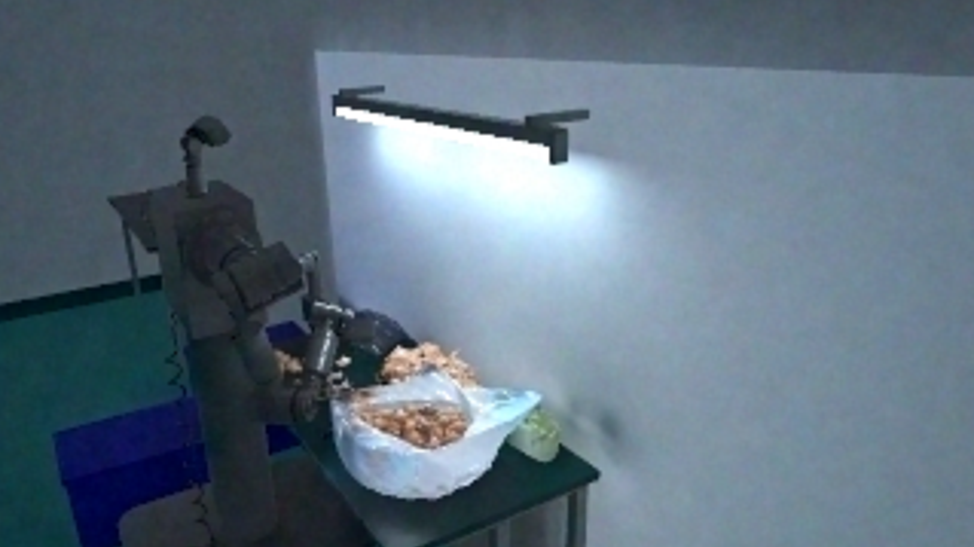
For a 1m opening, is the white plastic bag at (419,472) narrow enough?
yes

